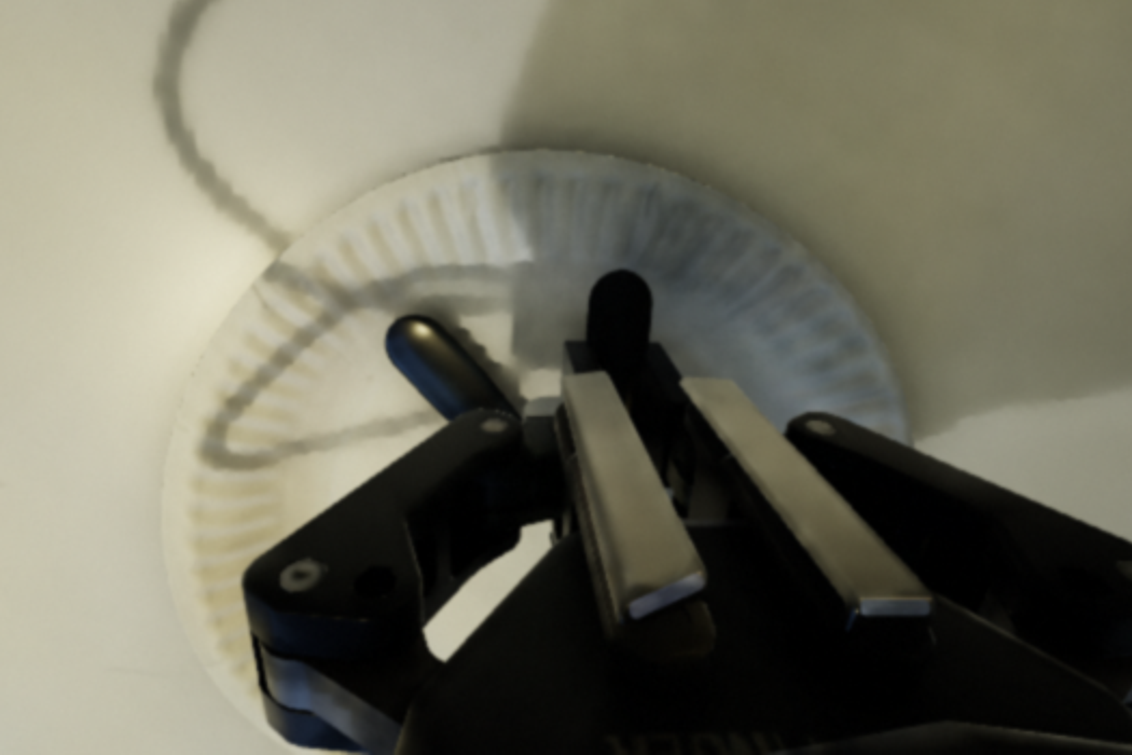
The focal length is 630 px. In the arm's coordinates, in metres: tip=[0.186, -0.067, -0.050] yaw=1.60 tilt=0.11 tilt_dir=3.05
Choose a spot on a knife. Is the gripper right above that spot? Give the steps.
Knife: at (445, 378)
Going straight down, the gripper lands at: (594, 354)
Offset right in the picture: about -0.045 m
Offset up in the picture: about -0.006 m
Picture right, in the arm's axes = (cos(yaw), sin(yaw)) = (cos(1.60), sin(1.60)) = (-0.029, 1.000)
Picture up, in the arm's axes = (-sin(yaw), cos(yaw)) = (-1.000, -0.029)
Move = offset right * picture right + offset up * picture up = -0.045 * (-0.029, 1.000) + (-0.006) * (-1.000, -0.029) = (0.007, -0.045) m
Goal = tip + move = (0.186, -0.067) + (0.007, -0.045) = (0.193, -0.112) m
Distance to move = sqrt(0.007^2 + (-0.045)^2) = 0.046 m
Lined up (within 0.02 m)? 0.046 >= 0.02, so no
